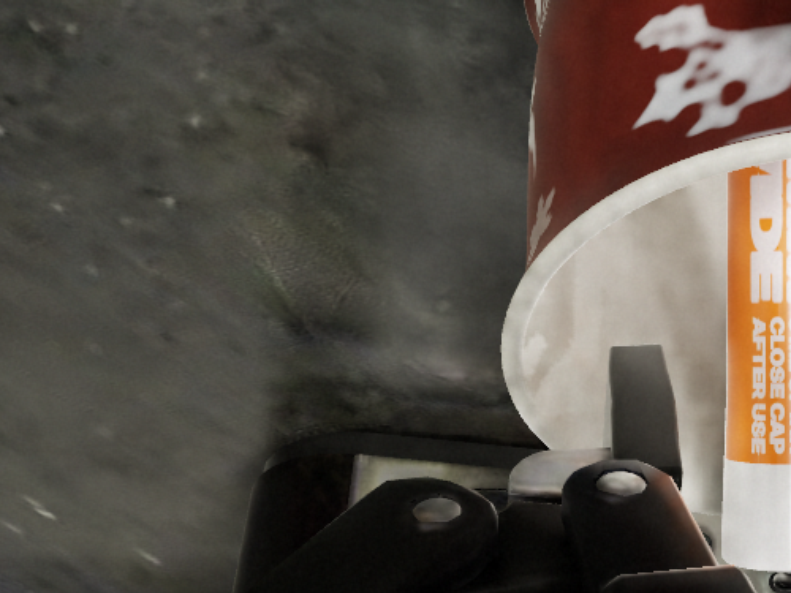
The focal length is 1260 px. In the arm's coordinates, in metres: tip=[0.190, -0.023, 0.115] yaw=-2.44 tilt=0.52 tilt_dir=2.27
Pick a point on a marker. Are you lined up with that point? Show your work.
Marker: at (760, 318)
Going straight down, the gripper lands at: (744, 153)
Error right in the image: about 0.003 m
Error up in the image: about -0.015 m
Image right, in the arm's axes = (cos(yaw), sin(yaw)) = (cos(-2.44), sin(-2.44)) = (-0.764, -0.645)
Image up, in the arm's axes = (-sin(yaw), cos(yaw)) = (0.645, -0.764)
Move = error right * image right + error up * image up = 0.003 * (-0.764, -0.645) + (-0.015) * (0.645, -0.764) = (-0.012, 0.010) m
Goal = tip + move = (0.190, -0.023) + (-0.012, 0.010) = (0.178, -0.013) m
Distance to move = sqrt((-0.012)^2 + 0.010^2) = 0.016 m
Lined up (within 0.02 m)? 0.016 < 0.02, so yes
